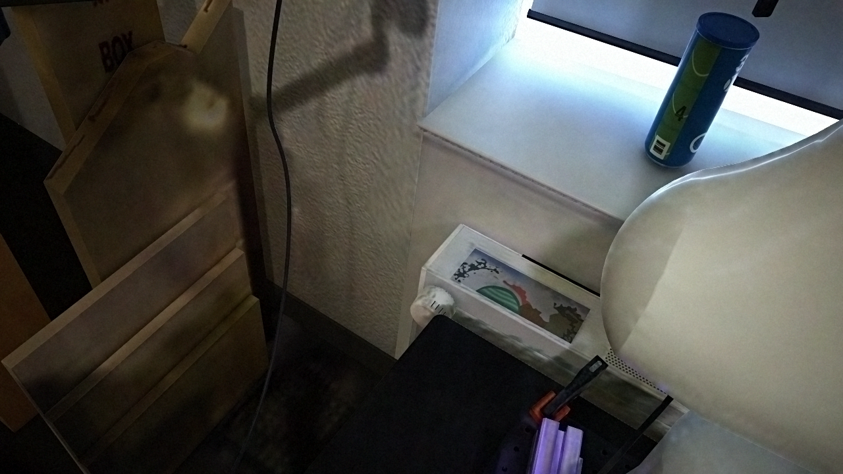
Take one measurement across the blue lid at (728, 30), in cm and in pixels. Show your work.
True size ≈ 7.5 cm
Edges: (697, 20), (757, 40)
Apparent size = sqrt((757 - 697)^2 + (40 - 20)^2) = 63 px
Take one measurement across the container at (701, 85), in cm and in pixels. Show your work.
True size ≈ 7.2 cm
Edges: (668, 87), (717, 112)
Apparent size = sqrt((717 - 668)^2 + (112 - 87)^2) = 55 px
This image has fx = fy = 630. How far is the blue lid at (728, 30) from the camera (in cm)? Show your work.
Distance = focal length * true size / apparent size = 630 * 7.5 / 63 = 75.0 cm
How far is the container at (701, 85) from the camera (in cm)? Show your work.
Distance = focal length * true size / apparent size = 630 * 7.2 / 55 = 82.5 cm
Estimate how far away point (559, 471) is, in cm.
58.2
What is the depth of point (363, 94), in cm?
99.4
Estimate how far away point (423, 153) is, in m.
1.00
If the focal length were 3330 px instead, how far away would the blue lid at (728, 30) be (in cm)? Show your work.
Distance = focal length * true size / apparent size = 3330 * 7.5 / 63 = 396.4 cm
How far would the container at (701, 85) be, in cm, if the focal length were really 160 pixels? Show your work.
Distance = focal length * true size / apparent size = 160 * 7.2 / 55 = 20.9 cm
